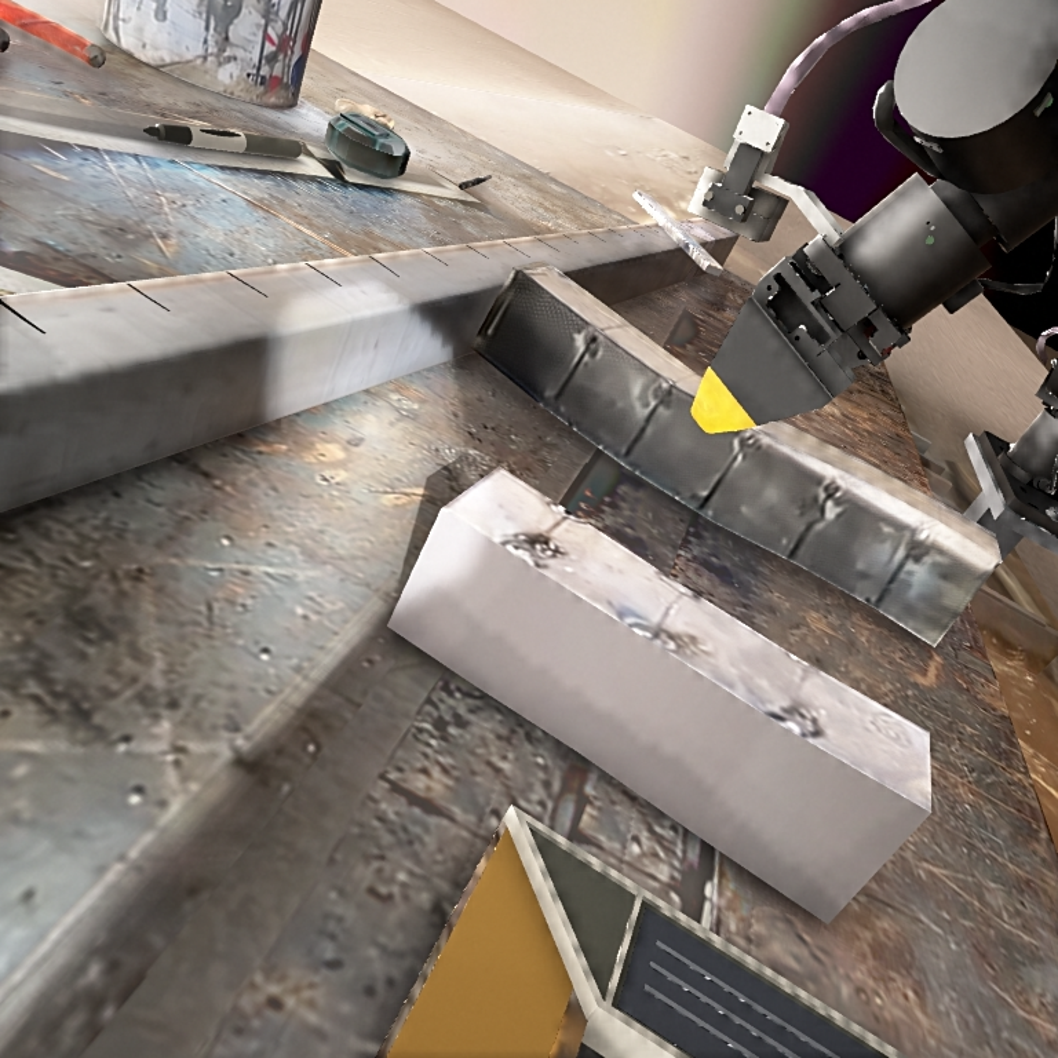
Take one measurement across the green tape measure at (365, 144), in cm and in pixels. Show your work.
Real span ~ 7.2 cm
Edge pixels: (326, 128), (407, 162)
Span in the image = sqrt((407 - 326)**2 + (162 - 128)**2) = 88 px
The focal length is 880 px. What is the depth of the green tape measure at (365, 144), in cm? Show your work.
Distance = focal length * real span / span in the image = 880 * 7.2 / 88 = 72.0 cm
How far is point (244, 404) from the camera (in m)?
0.352
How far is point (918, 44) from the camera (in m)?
0.337
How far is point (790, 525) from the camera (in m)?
0.473
